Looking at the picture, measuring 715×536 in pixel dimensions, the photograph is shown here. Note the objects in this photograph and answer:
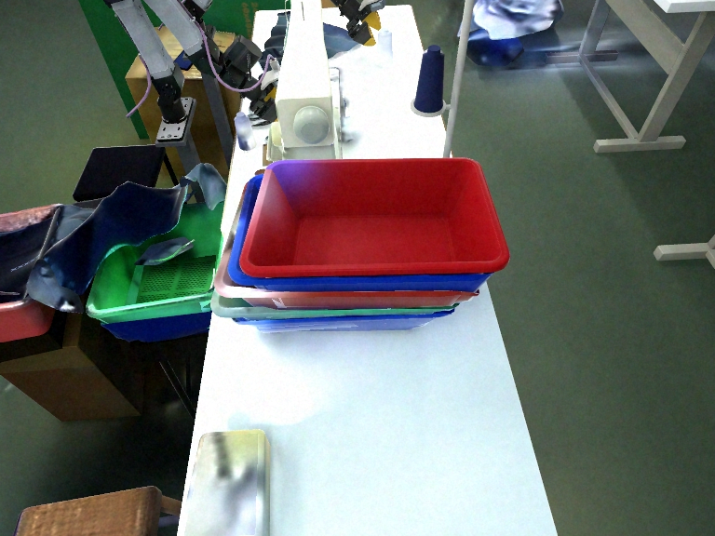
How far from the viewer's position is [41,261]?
1.190m

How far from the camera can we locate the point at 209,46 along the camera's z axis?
4.054 feet

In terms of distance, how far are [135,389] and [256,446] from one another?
1.098m

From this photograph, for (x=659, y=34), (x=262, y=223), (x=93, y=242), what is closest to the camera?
(x=262, y=223)

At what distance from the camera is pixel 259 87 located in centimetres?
132.9

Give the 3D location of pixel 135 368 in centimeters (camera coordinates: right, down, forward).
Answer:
(-77.5, 35.3, 170.9)

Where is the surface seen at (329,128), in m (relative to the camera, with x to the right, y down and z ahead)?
(-0.061, -0.300, 1.055)

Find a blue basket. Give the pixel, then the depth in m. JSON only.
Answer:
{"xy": [409, 282], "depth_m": 0.771}

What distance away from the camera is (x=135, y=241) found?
1204 millimetres

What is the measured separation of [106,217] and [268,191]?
52.8cm

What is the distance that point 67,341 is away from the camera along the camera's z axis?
4.342 ft

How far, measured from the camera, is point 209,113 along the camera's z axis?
2.175 metres

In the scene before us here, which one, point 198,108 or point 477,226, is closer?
point 477,226

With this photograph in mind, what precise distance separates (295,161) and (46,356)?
94.8 cm

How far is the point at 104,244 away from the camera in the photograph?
45.85 inches

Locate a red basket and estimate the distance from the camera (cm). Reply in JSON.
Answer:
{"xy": [329, 239], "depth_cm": 94.6}

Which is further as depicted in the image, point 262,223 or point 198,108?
point 198,108

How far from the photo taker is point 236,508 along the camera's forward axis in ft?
2.309

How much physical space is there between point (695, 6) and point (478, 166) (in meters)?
1.612
